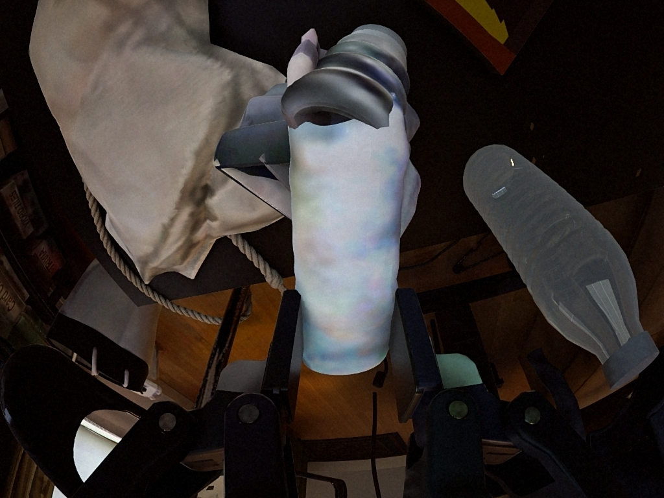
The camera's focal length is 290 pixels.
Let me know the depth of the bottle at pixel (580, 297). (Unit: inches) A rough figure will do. Maybe 4 in.
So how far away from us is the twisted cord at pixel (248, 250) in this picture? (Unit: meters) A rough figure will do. 0.27 m.
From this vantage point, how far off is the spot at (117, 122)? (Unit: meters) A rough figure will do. Looks like 0.15 m.
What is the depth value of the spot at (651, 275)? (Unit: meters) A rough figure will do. Around 0.35 m.
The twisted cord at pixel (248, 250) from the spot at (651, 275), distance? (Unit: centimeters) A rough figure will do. My estimate is 80 cm.
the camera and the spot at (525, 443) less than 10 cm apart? Yes.
